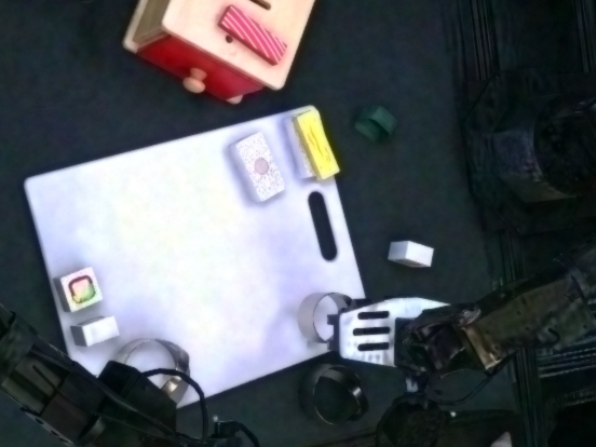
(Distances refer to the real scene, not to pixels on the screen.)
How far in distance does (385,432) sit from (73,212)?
15.07 inches

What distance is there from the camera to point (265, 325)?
1369 millimetres

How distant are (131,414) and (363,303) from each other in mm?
431

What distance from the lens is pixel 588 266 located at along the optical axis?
3.669 feet

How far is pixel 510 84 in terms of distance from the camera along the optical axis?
1.534m

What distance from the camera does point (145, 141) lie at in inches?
51.79

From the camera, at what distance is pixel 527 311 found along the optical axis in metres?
1.107

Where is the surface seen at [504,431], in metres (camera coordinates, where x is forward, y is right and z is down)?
(1.667, 0.273, 0.274)

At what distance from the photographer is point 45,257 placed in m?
1.247

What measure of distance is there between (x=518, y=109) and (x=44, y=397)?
0.847 meters

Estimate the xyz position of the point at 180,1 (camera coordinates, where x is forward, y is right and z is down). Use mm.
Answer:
(1224, -117, -221)

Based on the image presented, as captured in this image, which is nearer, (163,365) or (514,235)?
(163,365)

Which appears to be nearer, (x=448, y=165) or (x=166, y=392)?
(x=166, y=392)

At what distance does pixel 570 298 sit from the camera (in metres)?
1.105

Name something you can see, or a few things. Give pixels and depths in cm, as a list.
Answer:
- white sushi slice [71, 293]: 123.4 cm
- small biscuit cutter [344, 299]: 131.0 cm
- white block [271, 181]: 135.8 cm
- wooden box [226, 71]: 126.5 cm

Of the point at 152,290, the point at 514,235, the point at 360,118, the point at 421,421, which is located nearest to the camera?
the point at 421,421

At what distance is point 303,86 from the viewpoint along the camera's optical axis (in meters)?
1.419

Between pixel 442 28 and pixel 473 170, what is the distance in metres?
0.181
